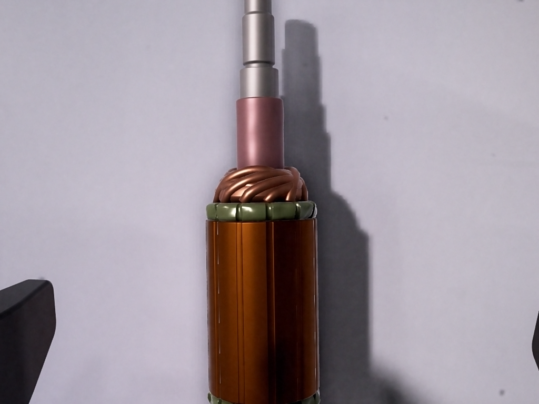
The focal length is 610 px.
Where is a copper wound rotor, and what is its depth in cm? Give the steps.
Pixel: (243, 298)
Edges: (210, 202), (313, 201)
Span in the image = sqrt((313 - 210)^2 + (202 - 201)^2) = 103 px
Physical span: about 2.9 cm
Distance = focal length * physical span / span in the image = 610 * 2.9 / 103 = 17.2 cm
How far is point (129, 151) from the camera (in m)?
0.19
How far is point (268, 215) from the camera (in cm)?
16.2
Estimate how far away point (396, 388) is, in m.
0.20
